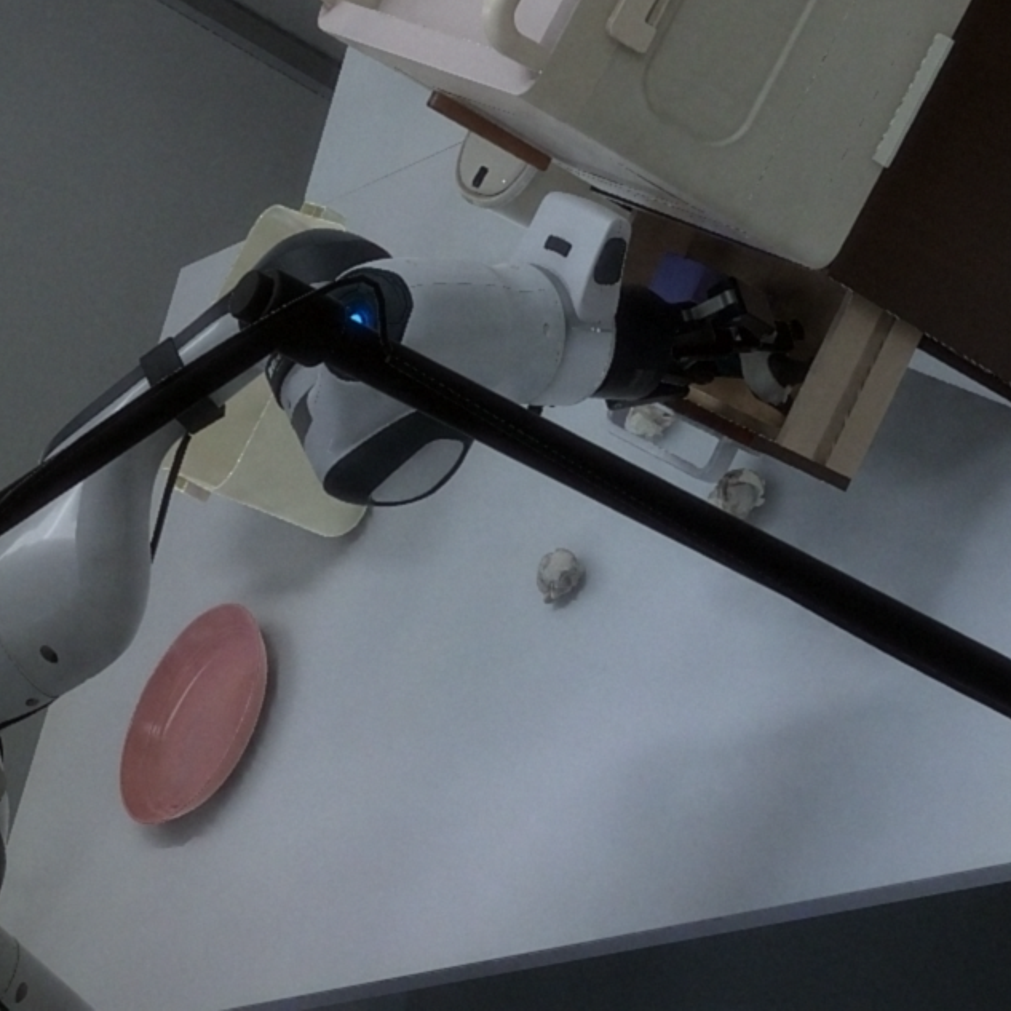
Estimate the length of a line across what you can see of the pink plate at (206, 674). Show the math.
Actual size ~ 19.8 cm
Edges: (142, 823), (248, 610)
Size in pixels = sqrt((248 - 142)**2 + (823 - 610)**2) = 238 px
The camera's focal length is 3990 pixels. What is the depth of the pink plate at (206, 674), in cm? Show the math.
Depth = focal length * actual size / size in pixels = 3990 * 19.8 / 238 = 331.9 cm
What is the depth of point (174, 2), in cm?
446.0
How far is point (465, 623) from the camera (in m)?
3.120
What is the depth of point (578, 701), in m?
2.942
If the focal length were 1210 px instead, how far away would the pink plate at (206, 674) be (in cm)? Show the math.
Depth = focal length * actual size / size in pixels = 1210 * 19.8 / 238 = 100.7 cm
